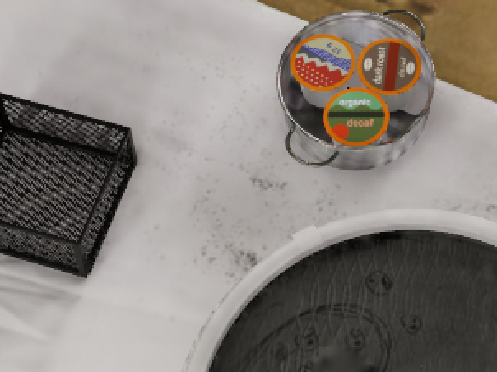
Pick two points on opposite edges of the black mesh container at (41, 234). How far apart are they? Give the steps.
True size ≈ 11.5 cm
Edges: (16, 258), (60, 108)
Size in pixels = √((60 - 16)² + (258 - 108)²) = 156 px
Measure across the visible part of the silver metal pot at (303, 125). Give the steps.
True size ≈ 12.6 cm
Edges: (345, 11), (369, 169)
Size in pixels = √((369 - 345)² + (169 - 11)²) = 160 px
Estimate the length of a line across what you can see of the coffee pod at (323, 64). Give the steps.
True size ≈ 5.0 cm
Edges: (300, 85), (348, 44)
Size in pixels = √((348 - 300)² + (85 - 44)²) = 63 px
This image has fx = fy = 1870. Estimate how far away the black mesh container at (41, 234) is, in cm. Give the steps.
Distance from the camera = focal length × true size / size in pixels = 1870 × 11.5 / 156 = 137.9 cm
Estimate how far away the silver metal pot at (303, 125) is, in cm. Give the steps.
Distance from the camera = focal length × true size / size in pixels = 1870 × 12.6 / 160 = 147.3 cm
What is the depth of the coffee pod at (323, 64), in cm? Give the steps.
Distance from the camera = focal length × true size / size in pixels = 1870 × 5.0 / 63 = 148.4 cm
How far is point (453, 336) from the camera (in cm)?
120.8
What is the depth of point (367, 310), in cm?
121.3
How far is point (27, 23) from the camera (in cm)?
150.2
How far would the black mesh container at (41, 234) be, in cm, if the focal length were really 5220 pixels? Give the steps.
Distance from the camera = focal length × true size / size in pixels = 5220 × 11.5 / 156 = 384.8 cm
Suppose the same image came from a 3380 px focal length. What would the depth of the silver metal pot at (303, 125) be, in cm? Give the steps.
Distance from the camera = focal length × true size / size in pixels = 3380 × 12.6 / 160 = 266.2 cm
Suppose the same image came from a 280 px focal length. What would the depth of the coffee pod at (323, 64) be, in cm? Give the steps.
Distance from the camera = focal length × true size / size in pixels = 280 × 5.0 / 63 = 22.2 cm
